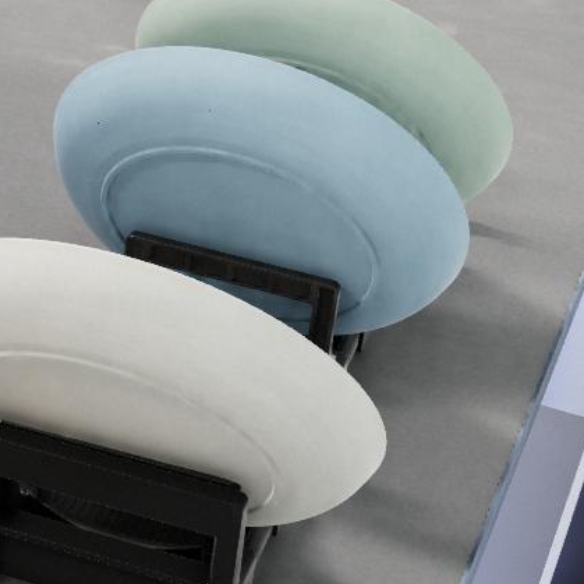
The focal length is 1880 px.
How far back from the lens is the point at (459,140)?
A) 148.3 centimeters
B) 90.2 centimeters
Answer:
B
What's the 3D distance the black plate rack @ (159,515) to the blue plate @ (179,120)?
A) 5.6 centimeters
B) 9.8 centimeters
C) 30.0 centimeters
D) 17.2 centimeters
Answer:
D
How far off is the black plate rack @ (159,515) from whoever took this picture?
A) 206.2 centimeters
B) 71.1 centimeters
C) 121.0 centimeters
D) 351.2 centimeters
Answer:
B
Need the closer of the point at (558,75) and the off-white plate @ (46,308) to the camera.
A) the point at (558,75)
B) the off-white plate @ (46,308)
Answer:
B
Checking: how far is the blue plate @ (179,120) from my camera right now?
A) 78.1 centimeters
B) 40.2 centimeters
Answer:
A
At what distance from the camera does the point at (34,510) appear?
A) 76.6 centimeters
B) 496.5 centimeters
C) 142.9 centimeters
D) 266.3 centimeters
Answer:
A
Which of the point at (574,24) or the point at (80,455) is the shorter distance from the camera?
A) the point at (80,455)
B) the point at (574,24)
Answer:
A
